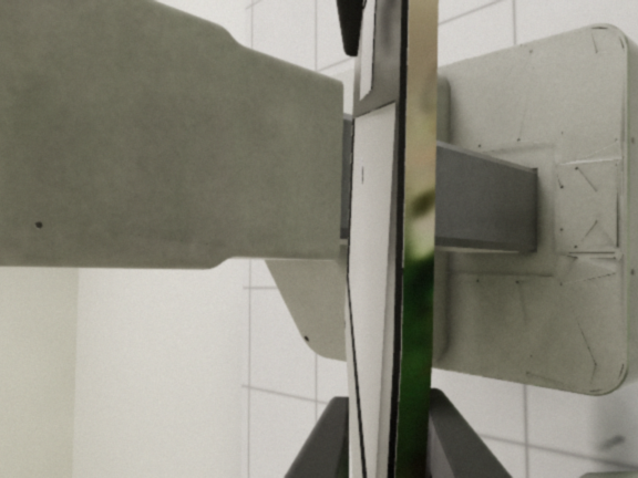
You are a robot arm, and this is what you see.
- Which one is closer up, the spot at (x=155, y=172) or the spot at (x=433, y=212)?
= spot at (x=433, y=212)
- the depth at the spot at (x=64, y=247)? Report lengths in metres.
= 0.349
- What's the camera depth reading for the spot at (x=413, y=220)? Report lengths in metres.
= 0.093
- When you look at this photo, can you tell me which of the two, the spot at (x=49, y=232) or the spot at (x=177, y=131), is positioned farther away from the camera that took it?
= spot at (x=177, y=131)
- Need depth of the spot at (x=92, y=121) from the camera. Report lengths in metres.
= 0.361
